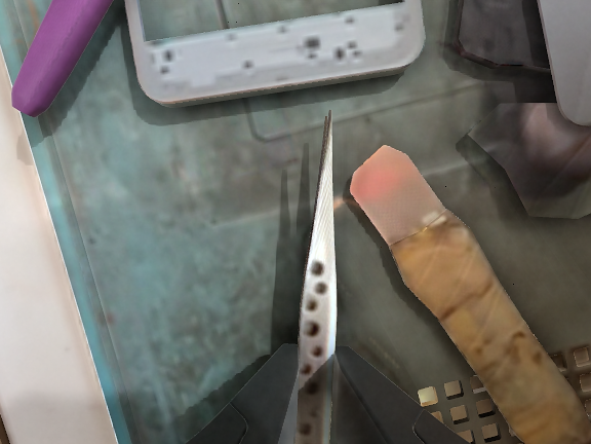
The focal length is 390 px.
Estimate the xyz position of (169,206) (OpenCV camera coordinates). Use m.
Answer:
(-0.035, -0.004, 0.109)

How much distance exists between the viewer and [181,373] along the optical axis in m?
0.112

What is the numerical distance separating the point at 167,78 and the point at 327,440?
10.3 centimetres

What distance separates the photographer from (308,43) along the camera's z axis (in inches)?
3.90

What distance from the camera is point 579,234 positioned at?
0.109 meters

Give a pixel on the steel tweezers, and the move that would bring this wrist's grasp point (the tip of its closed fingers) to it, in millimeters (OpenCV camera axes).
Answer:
(315,427), offset (1, 16, -3)

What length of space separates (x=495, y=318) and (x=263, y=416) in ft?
0.238

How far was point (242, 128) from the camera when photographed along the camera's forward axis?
0.352 ft

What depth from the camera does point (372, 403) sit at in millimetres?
71

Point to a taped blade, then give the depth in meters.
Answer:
(433,231), 0.105 meters

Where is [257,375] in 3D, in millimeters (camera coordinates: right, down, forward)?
(-8, 32, 81)

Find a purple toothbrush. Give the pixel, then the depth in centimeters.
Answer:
(44,52), 9.2 centimeters

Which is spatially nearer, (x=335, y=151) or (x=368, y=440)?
(x=368, y=440)

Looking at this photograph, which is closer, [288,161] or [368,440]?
[368,440]

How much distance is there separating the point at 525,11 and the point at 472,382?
103mm

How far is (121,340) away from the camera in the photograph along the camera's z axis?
0.111m

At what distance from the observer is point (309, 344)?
0.098m

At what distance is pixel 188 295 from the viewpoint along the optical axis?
0.110 m
